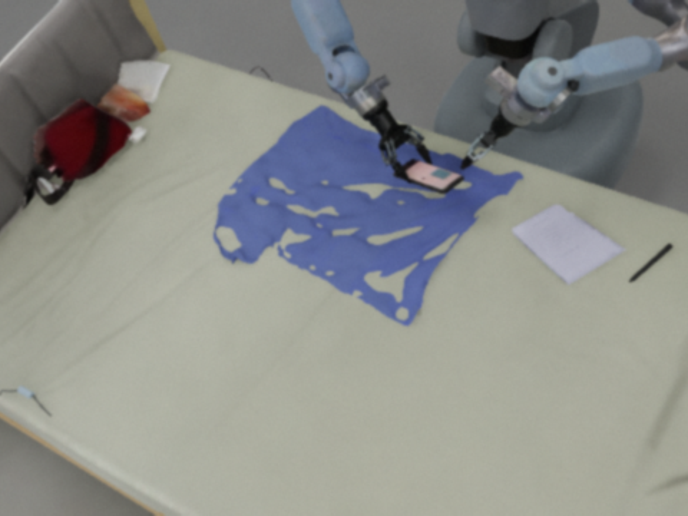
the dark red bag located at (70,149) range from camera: 8.6ft
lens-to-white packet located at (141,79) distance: 9.2ft
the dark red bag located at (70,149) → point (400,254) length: 3.2ft
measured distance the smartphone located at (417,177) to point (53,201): 3.4ft
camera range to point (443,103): 9.5ft
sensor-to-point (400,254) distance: 7.6ft
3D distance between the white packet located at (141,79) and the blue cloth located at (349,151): 2.3ft
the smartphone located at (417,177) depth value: 7.5ft
